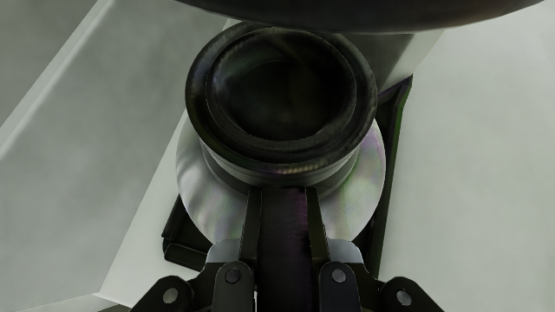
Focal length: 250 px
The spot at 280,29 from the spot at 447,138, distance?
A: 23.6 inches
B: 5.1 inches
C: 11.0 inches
C
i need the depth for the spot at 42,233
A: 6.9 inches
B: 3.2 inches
A
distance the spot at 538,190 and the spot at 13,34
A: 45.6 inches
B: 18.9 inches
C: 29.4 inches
B
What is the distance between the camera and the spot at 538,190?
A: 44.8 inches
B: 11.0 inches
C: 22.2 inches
B
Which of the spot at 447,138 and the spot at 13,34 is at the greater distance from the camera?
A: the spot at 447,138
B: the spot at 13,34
A
